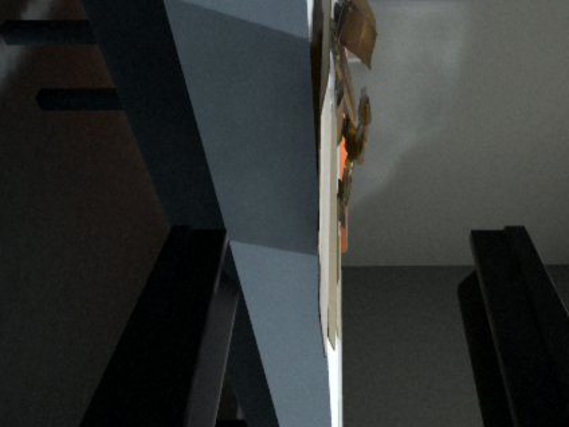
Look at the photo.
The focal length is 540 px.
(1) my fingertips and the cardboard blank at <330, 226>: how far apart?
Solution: 54 mm
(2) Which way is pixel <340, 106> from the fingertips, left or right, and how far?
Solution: left: 4 mm
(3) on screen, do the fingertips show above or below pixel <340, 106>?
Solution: below
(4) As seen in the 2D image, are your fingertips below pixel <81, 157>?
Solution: yes
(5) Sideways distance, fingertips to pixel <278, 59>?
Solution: left: 16 mm
